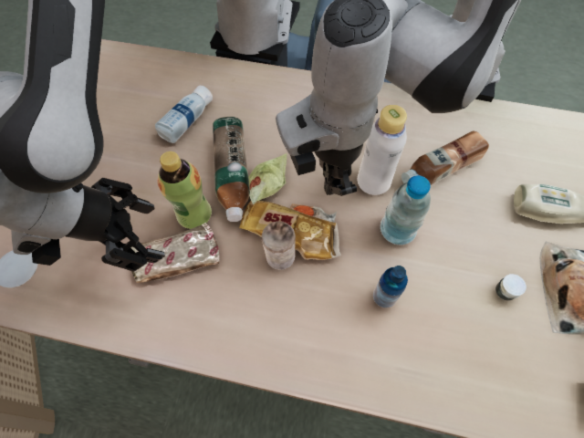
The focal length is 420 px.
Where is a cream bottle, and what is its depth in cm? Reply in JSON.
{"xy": [548, 203], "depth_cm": 77.1}
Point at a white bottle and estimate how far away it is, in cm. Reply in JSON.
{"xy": [382, 167], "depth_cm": 74.9}
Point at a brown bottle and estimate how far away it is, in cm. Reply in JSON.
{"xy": [449, 158], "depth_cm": 81.5}
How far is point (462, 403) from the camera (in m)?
0.66
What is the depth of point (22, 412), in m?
1.19
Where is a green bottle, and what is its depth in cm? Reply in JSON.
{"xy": [181, 193], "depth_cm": 69.0}
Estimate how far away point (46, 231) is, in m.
0.53
